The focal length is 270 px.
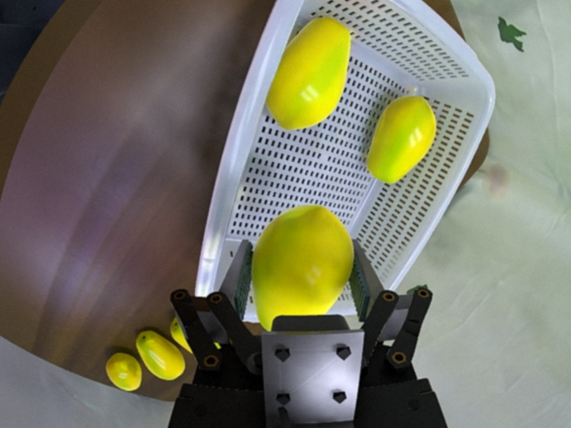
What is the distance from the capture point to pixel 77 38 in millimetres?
158

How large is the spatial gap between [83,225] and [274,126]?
25.4 cm

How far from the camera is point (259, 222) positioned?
325 mm

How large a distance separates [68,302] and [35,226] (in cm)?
14.2

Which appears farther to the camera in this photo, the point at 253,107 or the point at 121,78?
the point at 121,78

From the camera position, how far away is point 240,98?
0.517 feet

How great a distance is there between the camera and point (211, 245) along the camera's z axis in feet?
0.670

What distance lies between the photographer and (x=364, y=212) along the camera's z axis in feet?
1.208

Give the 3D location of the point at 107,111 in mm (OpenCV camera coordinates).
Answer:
(-176, -99, 208)

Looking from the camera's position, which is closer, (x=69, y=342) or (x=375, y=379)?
(x=375, y=379)

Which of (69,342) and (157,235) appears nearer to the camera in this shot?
(157,235)

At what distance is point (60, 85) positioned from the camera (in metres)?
0.174

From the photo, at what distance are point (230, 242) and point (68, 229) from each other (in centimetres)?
21.2

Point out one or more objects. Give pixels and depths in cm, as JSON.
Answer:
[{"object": "white plastic basket", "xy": [462, 93], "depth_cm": 24.1}, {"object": "yellow papaya", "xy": [309, 268], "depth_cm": 14.6}]

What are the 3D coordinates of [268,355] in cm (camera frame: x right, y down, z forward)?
(-0.5, 3.8, 6.5)

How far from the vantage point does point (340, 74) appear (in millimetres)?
197

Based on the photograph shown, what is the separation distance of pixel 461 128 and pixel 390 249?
181 mm

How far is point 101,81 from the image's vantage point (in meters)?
0.191
